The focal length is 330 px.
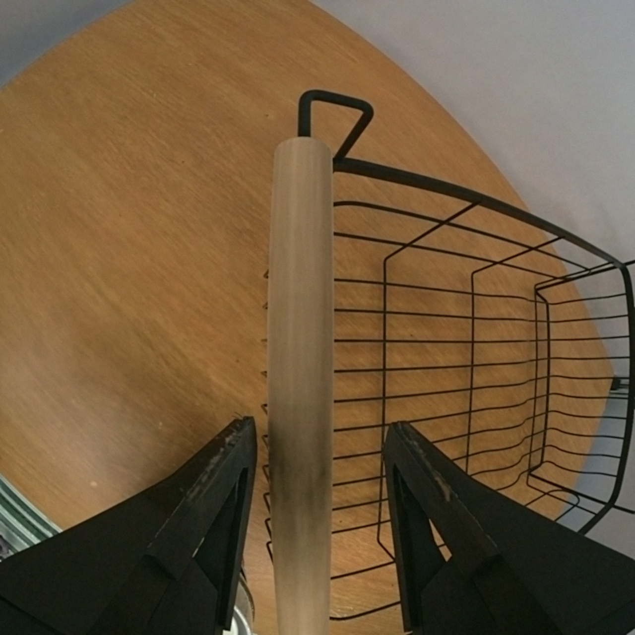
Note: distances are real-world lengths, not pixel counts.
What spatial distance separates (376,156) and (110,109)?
30.2cm

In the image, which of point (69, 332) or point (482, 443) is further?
point (482, 443)

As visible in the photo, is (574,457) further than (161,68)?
Yes

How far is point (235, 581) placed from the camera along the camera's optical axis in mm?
64

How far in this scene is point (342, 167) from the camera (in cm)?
15.4

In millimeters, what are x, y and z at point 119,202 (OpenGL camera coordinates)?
(-181, 105, -250)

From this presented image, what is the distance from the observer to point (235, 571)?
2.55 inches

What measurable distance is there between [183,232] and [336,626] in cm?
47.7

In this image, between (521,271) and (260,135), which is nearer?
(260,135)

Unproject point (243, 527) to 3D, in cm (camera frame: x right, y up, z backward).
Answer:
(-2.0, -5.7, -7.5)

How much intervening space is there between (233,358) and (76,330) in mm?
145

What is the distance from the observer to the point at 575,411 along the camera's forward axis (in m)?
0.45

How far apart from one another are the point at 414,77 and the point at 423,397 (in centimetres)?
45.2

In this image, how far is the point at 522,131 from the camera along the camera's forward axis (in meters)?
0.35

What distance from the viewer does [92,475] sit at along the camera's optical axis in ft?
0.73

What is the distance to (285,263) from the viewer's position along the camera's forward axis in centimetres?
8.8

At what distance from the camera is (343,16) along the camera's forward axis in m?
0.35

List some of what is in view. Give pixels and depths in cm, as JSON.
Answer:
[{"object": "black wire dish rack", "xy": [300, 464], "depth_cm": 8.2}]
